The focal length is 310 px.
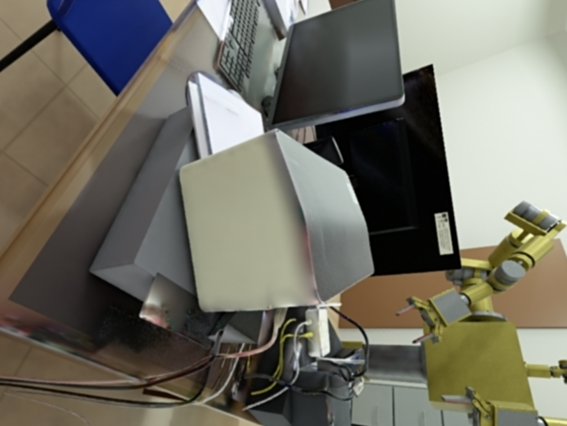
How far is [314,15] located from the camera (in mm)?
1789

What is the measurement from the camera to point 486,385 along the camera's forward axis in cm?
106.7

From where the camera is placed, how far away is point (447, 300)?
989mm

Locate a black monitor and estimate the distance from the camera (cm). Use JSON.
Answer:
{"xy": [310, 78], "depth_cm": 96.5}

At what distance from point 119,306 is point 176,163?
0.765ft

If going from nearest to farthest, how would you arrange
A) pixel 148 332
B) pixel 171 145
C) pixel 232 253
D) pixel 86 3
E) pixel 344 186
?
pixel 232 253, pixel 148 332, pixel 171 145, pixel 344 186, pixel 86 3

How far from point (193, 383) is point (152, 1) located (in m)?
1.203

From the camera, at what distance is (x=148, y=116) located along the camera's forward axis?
580 millimetres

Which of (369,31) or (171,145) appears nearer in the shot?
(171,145)

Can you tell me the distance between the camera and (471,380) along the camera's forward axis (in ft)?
3.584

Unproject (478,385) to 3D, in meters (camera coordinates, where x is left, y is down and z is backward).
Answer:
(-0.661, 0.601, -1.076)

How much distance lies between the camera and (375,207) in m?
1.047

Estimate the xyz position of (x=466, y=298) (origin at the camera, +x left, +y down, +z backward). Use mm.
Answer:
(-555, 275, -999)

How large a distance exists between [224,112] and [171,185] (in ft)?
0.665

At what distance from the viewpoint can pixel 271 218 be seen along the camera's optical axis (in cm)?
38.7

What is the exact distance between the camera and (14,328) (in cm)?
31.5

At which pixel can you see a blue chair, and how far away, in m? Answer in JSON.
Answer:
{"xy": [108, 3], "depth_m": 0.941}

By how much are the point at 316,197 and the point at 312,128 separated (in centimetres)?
102.9
